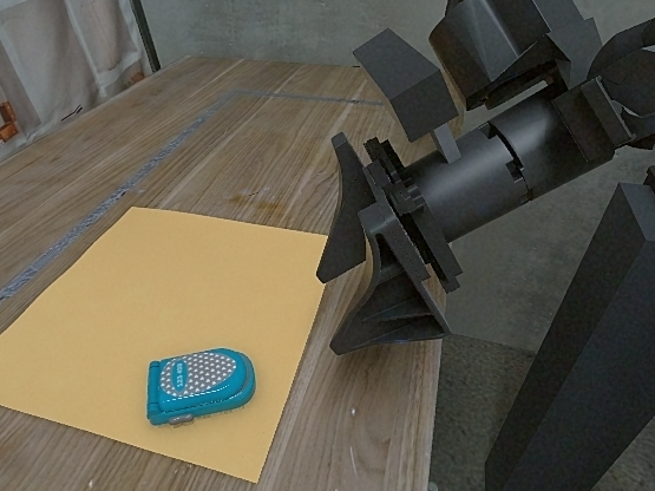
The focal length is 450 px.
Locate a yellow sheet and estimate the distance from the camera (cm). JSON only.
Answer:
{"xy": [222, 289], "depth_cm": 48.6}

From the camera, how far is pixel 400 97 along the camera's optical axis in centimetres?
20.3

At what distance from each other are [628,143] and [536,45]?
69mm

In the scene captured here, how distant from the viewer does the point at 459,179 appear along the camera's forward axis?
264 millimetres

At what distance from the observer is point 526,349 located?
1515 mm

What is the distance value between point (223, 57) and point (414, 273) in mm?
1105

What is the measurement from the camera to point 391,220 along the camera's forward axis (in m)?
0.224

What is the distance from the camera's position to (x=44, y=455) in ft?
1.125

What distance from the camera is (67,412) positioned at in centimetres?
36.9

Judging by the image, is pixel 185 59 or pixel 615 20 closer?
pixel 615 20

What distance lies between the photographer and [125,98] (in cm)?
93.7

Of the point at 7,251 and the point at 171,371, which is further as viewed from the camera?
the point at 7,251

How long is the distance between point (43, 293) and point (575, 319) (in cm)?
77.1

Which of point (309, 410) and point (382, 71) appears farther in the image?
point (309, 410)

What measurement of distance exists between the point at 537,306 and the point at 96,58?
1.358 metres

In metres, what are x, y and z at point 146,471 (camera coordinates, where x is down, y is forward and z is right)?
(0.173, 0.336, -0.139)

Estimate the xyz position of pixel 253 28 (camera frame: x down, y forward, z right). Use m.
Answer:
(-0.546, 1.101, -0.189)

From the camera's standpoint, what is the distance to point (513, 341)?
1.512 meters

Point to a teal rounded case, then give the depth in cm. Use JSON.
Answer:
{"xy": [215, 383], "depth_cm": 36.3}
